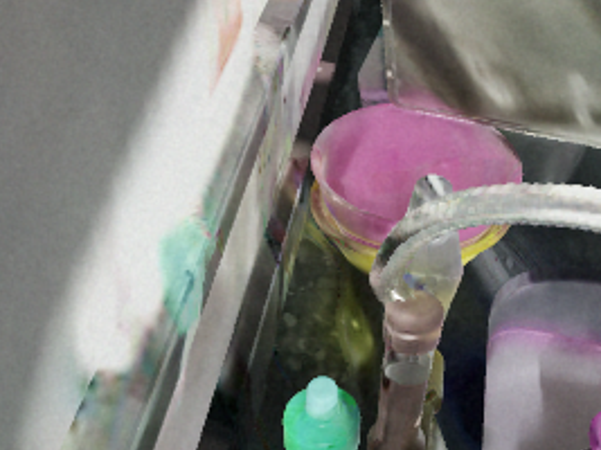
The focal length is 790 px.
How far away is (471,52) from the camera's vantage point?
82.6 cm

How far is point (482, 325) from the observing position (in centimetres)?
68.7

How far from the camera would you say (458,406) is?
61.7cm

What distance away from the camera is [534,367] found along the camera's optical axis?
82.8 centimetres

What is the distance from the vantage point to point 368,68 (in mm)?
805

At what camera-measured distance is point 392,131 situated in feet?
2.494

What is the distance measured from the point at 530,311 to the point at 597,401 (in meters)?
0.132

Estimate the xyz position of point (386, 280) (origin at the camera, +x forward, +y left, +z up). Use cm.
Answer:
(40.3, -4.5, -2.9)

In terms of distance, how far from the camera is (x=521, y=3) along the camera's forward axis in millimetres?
922

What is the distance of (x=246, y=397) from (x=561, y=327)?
0.390 metres

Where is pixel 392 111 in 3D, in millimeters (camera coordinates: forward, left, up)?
(751, -88, 105)

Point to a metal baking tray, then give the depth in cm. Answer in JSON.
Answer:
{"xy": [550, 32], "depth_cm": 86.4}

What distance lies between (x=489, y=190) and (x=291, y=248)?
39.9 centimetres

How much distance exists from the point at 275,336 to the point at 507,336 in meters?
0.264

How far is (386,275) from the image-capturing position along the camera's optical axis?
0.401 meters
